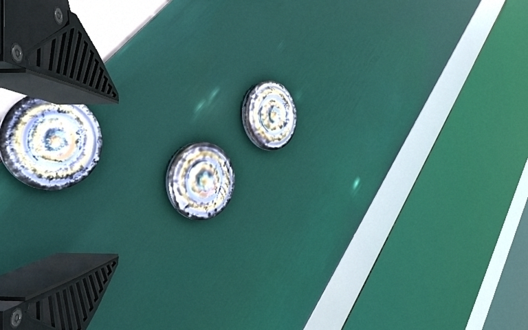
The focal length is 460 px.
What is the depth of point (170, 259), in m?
0.271
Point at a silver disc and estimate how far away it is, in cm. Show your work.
Position in the image: (210, 168)
Edge pixels: (200, 141), (200, 219)
Size in pixels = 219 − 141 = 78 px
Actual size ≈ 4.7 cm
Depth = focal length × actual size / size in pixels = 460 × 4.7 / 78 = 27.7 cm
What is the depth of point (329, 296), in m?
0.363
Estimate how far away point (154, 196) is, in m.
0.264
